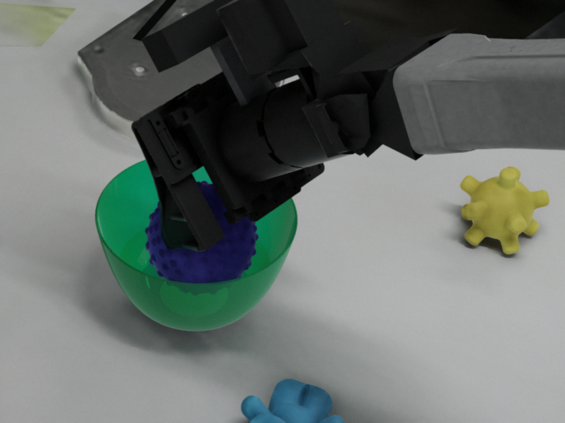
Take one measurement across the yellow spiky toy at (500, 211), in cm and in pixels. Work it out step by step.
True size ≈ 7.2 cm
Edge pixels: (462, 217), (547, 204)
Size in pixels = √((547 − 462)² + (217 − 204)²) = 86 px
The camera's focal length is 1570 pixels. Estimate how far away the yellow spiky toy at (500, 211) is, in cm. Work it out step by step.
Distance from the camera = focal length × true size ÷ size in pixels = 1570 × 7.2 ÷ 86 = 131.4 cm
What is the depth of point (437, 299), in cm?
123.7
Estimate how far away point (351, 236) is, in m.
1.29
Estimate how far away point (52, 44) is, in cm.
146.2
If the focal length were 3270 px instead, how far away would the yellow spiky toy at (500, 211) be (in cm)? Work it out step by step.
Distance from the camera = focal length × true size ÷ size in pixels = 3270 × 7.2 ÷ 86 = 273.8 cm
